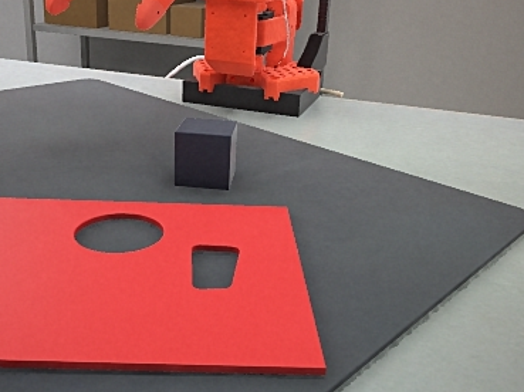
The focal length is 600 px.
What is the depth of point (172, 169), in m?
0.343
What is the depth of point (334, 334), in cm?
20.3
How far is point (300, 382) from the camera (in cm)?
17.9
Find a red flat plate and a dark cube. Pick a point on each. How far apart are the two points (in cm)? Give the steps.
Red flat plate: pixel (20, 290), depth ≈ 21.4 cm
Dark cube: pixel (213, 164), depth ≈ 31.3 cm
Gap in the image plane ≈ 7.9 cm
Depth gap = 31.3 − 21.4 = 9.9 cm
Total distance = √(gap in the image plane² + depth gap²) = √(7.9² + 9.9²) = 12.7 cm
